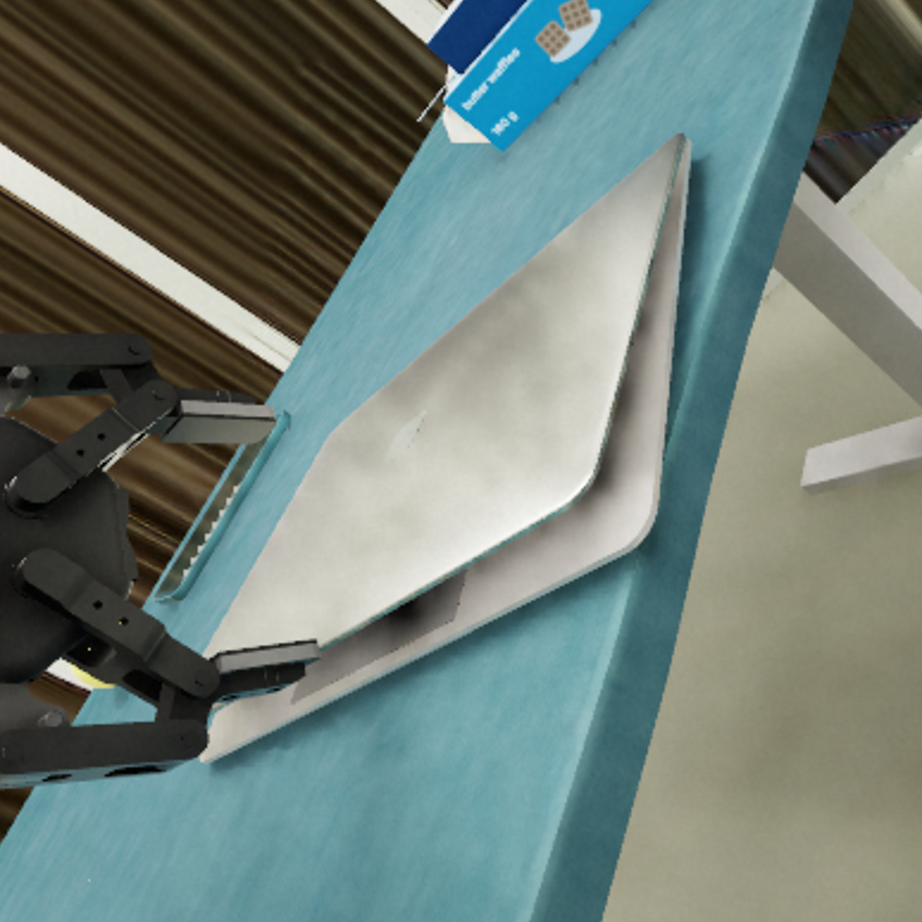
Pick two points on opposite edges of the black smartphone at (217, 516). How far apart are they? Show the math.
Physical size ≈ 18.0 cm
Edge pixels: (165, 604), (282, 409)
Apparent size = √((282 − 165)² + (604 − 409)²) = 227 px
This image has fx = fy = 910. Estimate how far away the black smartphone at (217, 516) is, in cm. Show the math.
Depth = focal length × physical size ÷ apparent size = 910 × 18.0 ÷ 227 = 72.2 cm
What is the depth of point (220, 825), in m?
0.384
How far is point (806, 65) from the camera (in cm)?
37.3
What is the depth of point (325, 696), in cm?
35.7
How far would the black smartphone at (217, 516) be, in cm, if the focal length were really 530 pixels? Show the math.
Depth = focal length × physical size ÷ apparent size = 530 × 18.0 ÷ 227 = 42.0 cm
